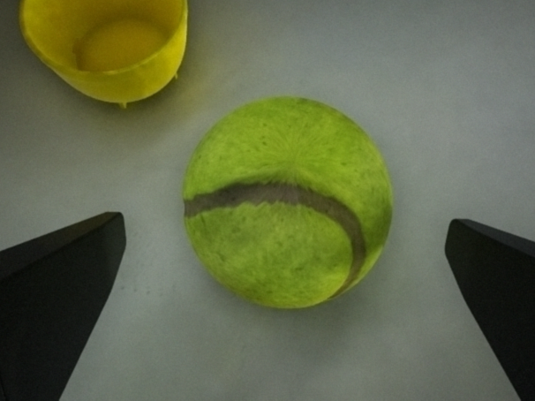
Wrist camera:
Looking at the image, is point 504,74 situated on the gripper's left or right?
Right.
whats the distance to point 299,7 from the gripper fingers
125 mm.
How big a vertical shift, in the gripper's own frame, aims the gripper at point 504,74?
33 mm up.
From this vantage point, how far off is point 504,74?
178 mm.
